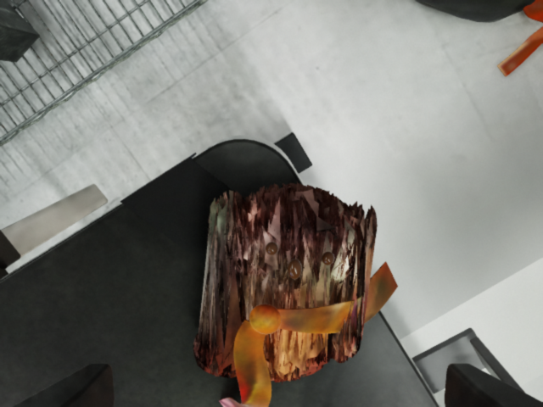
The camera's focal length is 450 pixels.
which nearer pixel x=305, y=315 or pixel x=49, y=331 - Pixel x=305, y=315.
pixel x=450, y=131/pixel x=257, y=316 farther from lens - Pixel x=450, y=131.
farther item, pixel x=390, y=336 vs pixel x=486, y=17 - Pixel x=486, y=17.
